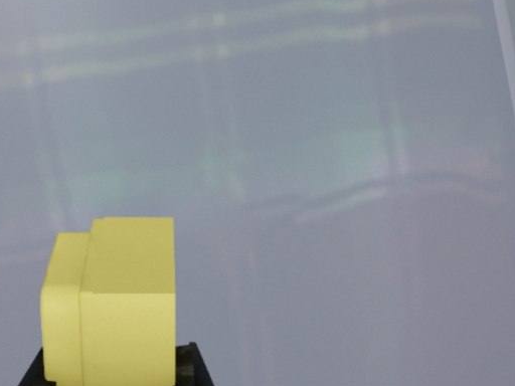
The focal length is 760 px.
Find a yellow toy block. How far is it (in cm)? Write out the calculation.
Pixel: (124, 265)
Endpoints: (40, 311), (174, 311)
Span in pixels = 174 - 40 = 134 px
Actual span ≈ 1.9 cm
Distance from the camera = focal length · actual span / span in pixels = 760 · 1.9 / 134 = 10.8 cm
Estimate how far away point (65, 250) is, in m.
0.116
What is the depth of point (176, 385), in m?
0.108
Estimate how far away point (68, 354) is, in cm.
10.7
